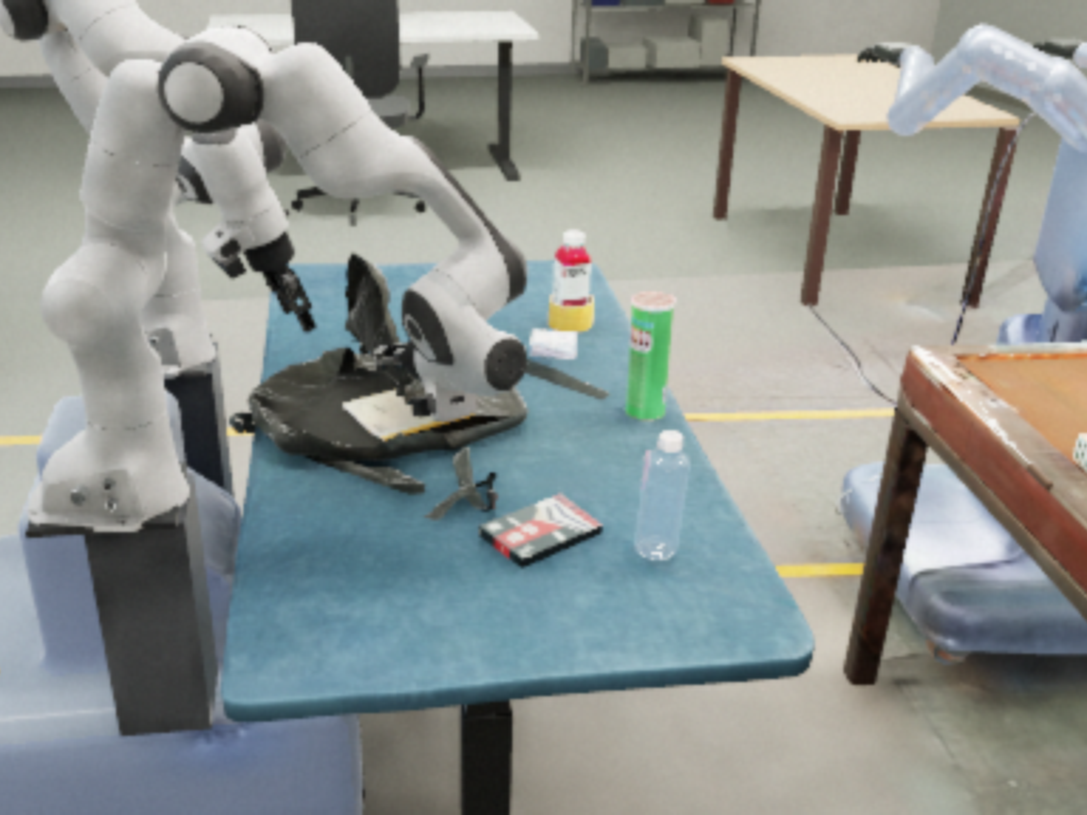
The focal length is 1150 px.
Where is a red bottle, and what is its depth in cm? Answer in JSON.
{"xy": [576, 287], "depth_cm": 220.4}
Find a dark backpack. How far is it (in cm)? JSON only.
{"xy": [290, 406], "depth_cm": 191.4}
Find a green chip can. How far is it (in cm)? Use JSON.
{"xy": [652, 355], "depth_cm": 184.9}
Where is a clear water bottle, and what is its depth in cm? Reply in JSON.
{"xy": [660, 482], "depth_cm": 148.6}
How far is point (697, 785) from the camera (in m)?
2.221
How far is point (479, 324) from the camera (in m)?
1.450
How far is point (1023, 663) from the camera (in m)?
2.547
